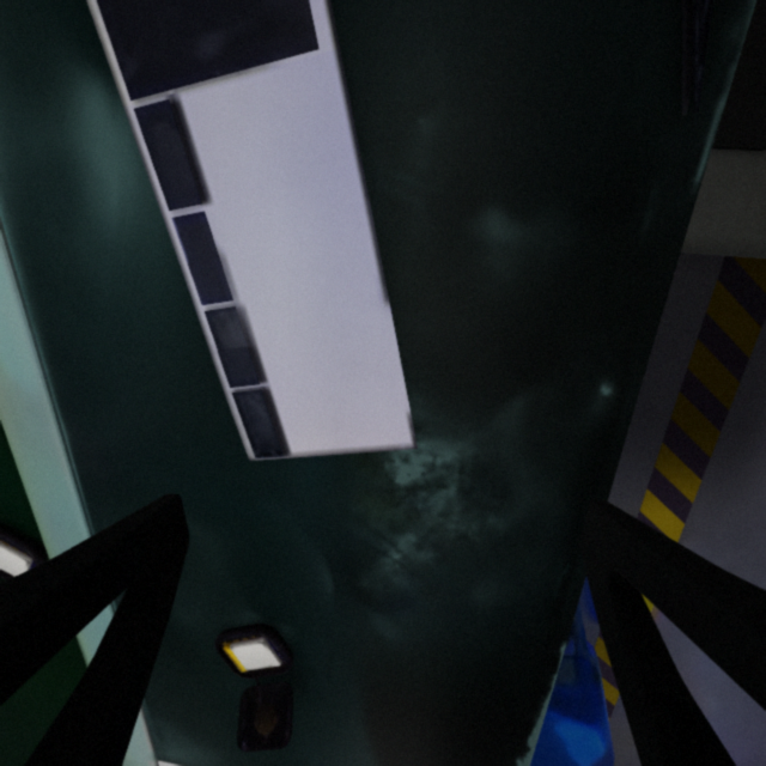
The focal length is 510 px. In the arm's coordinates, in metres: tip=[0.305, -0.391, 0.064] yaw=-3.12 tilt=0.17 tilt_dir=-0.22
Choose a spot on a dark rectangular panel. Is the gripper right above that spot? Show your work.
Dark rectangular panel: at (223, 335)
Spot straight below the gripper: (431, 328)
Offset right in the image ≈ -0.100 m
Offset up in the image ≈ -0.011 m
Image right, in the arm's axes = (cos(yaw), sin(yaw)) = (cos(-3.12), sin(-3.12)) = (-1.000, -0.022)
Image up, in the arm's axes = (-sin(yaw), cos(yaw)) = (0.022, -1.000)
Move = offset right × image right + offset up × image up = -0.100 × (-1.000, -0.022) + (-0.011) × (0.022, -1.000) = (0.100, 0.013) m
Target = tip + move = (0.305, -0.391) + (0.100, 0.013) = (0.405, -0.378) m
Length of the move = √(0.100² + 0.013²) = 0.101 m
Lined up (within 0.02 m)? 0.101 ≥ 0.02, so no
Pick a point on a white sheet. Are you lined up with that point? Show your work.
White sheet: at (223, 103)
Spot straight below the gripper: (431, 328)
Offset right in the image ≈ -0.088 m
Offset up in the image ≈ 0.088 m
Image right, in the arm's axes = (cos(yaw), sin(yaw)) = (cos(-3.12), sin(-3.12)) = (-1.000, -0.022)
Image up, in the arm's axes = (-sin(yaw), cos(yaw)) = (0.022, -1.000)
Move = offset right × image right + offset up × image up = -0.088 × (-1.000, -0.022) + 0.088 × (0.022, -1.000) = (0.090, -0.086) m
Target = tip + move = (0.305, -0.391) + (0.090, -0.086) = (0.395, -0.477) m
Length of the move = √(0.090² + (-0.086)²) = 0.124 m
Lined up (within 0.02 m)? 0.124 ≥ 0.02, so no
